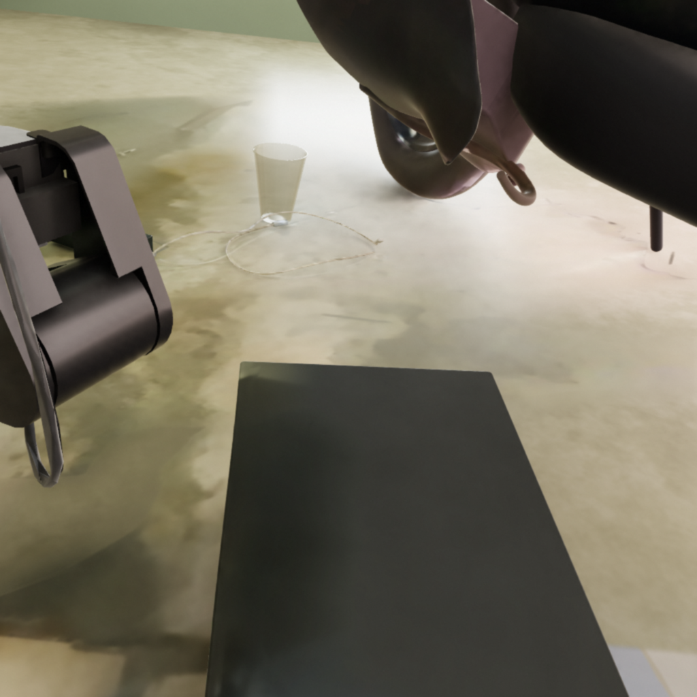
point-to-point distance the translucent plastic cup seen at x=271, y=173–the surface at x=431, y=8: 0.417m
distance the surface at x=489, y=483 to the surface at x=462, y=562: 0.078m
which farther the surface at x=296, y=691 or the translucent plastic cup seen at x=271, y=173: The translucent plastic cup seen at x=271, y=173
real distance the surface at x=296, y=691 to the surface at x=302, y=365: 0.291m
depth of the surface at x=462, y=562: 0.433m
